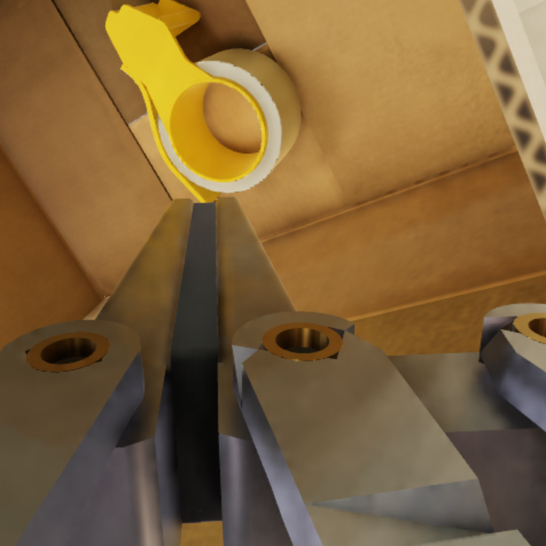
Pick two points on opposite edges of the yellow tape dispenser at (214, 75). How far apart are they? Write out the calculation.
Real span ~ 9.2 cm
Edge pixels: (147, 107), (263, 53)
Span in pixels = sqrt((263 - 147)**2 + (107 - 53)**2) = 128 px
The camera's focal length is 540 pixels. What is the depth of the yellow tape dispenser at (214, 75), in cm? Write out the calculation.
Depth = focal length * real span / span in pixels = 540 * 9.2 / 128 = 38.8 cm
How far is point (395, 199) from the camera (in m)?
0.396
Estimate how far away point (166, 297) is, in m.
0.061
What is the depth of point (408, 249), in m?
0.312
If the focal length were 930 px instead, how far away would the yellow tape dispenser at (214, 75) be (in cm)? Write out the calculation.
Depth = focal length * real span / span in pixels = 930 * 9.2 / 128 = 66.8 cm
